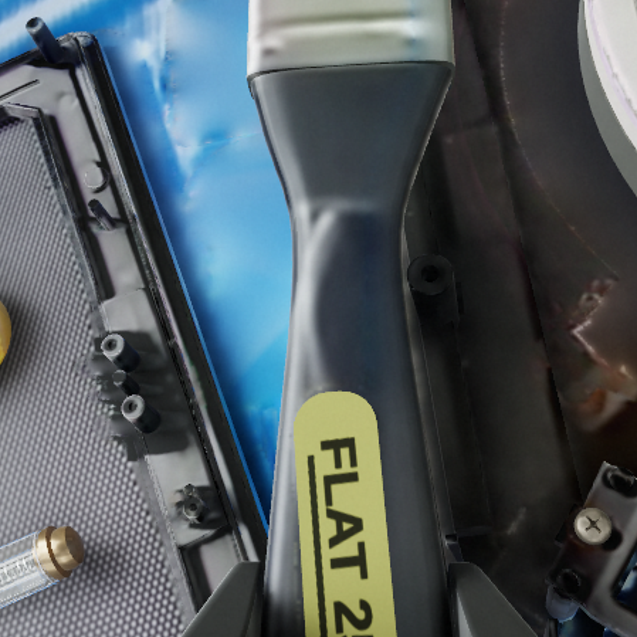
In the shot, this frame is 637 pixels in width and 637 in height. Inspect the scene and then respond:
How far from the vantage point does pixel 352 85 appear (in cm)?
11.5

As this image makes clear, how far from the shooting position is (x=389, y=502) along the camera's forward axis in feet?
0.324

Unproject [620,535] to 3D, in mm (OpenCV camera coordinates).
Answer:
(62, 44, 194)

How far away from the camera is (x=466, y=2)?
0.307 meters

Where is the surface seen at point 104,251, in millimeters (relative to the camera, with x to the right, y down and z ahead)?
(-70, -22, 296)

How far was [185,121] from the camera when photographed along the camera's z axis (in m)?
0.322

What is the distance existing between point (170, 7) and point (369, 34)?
0.252 meters

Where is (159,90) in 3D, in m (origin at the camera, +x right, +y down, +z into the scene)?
(-0.058, -0.083, 0.330)

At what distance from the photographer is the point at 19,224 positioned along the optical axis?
12.24 inches

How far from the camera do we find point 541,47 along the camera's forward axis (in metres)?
0.293

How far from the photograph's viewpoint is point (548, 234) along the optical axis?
26.6 cm

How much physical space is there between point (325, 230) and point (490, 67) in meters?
0.204

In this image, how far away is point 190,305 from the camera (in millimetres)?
286

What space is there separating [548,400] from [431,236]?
54mm

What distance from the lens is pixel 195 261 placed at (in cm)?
29.7

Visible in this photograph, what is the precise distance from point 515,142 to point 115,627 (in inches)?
7.10
